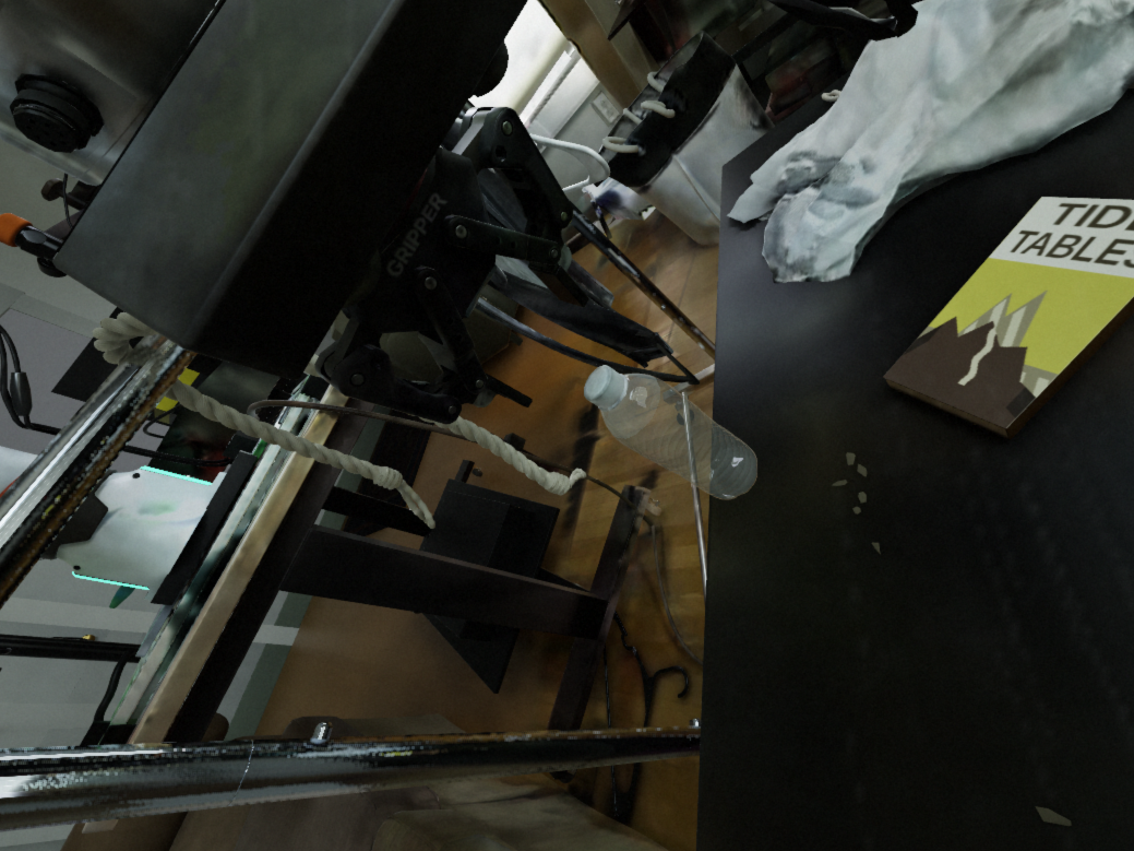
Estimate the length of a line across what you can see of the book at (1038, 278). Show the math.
Real span ≈ 10.5 cm
Edges: (1002, 242), (1104, 342)
Span in pixels = √((1104 - 1002)² + (342 - 242)²) = 143 px
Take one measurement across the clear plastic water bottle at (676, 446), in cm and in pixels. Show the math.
Real span ≈ 5.8 cm
Edges: (663, 467), (701, 410)
Span in pixels = √((701 - 663)² + (467 - 410)²) = 69 px
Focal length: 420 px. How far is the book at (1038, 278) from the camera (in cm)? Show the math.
Distance = focal length × real span / span in pixels = 420 × 10.5 / 143 = 30.8 cm
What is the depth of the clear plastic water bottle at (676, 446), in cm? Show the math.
Distance = focal length × real span / span in pixels = 420 × 5.8 / 69 = 35.3 cm
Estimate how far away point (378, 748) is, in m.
0.23
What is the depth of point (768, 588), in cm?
36.0
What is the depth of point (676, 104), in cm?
112.7
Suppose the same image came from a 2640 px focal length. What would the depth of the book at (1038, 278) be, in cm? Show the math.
Distance = focal length × real span / span in pixels = 2640 × 10.5 / 143 = 193.8 cm
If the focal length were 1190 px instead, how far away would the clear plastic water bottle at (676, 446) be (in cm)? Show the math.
Distance = focal length × real span / span in pixels = 1190 × 5.8 / 69 = 100.0 cm
